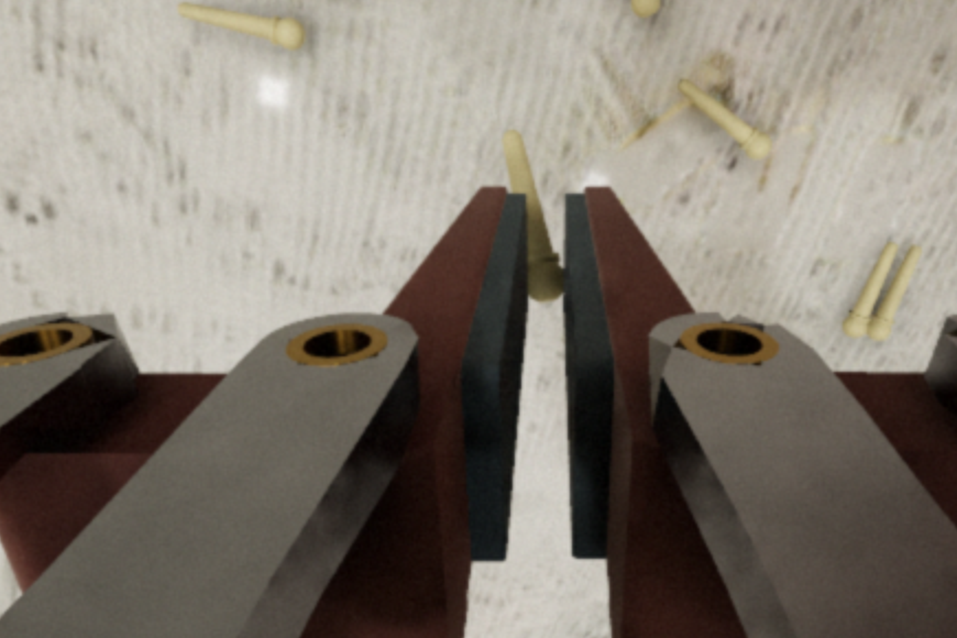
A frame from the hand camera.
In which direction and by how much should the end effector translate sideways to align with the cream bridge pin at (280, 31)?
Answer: 64 mm left.
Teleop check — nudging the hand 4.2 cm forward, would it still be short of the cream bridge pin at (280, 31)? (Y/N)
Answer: Y
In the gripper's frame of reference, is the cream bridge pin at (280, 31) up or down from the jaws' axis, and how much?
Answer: 31 mm up.
